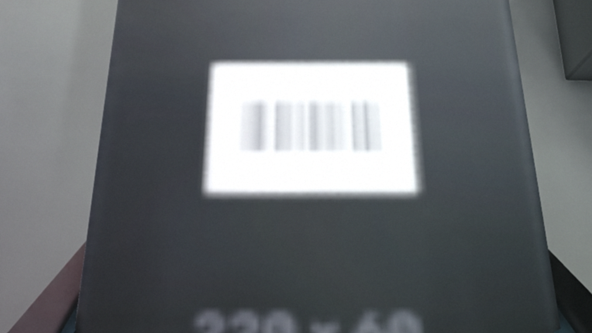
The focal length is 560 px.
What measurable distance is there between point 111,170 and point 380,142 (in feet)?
0.148

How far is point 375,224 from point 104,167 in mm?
45

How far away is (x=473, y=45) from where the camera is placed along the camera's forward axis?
10.0 centimetres

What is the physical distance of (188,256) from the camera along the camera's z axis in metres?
0.087

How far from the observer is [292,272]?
0.086 metres

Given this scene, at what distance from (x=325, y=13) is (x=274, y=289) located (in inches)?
2.00

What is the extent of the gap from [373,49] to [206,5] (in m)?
0.032

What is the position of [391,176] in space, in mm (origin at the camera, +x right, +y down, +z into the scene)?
(16, 2, 92)

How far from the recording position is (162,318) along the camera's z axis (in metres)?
0.084

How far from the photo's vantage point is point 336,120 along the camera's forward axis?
0.312 ft

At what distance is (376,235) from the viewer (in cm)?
8.8

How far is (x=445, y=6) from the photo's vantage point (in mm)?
103

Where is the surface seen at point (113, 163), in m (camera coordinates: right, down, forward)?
(-0.030, 0.000, 0.092)

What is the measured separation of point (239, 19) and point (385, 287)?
0.177ft

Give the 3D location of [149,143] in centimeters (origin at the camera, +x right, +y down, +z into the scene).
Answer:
(-2.5, -0.4, 9.4)

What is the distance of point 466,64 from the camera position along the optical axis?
0.099 meters

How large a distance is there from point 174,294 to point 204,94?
0.034m

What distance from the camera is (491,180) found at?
91 millimetres
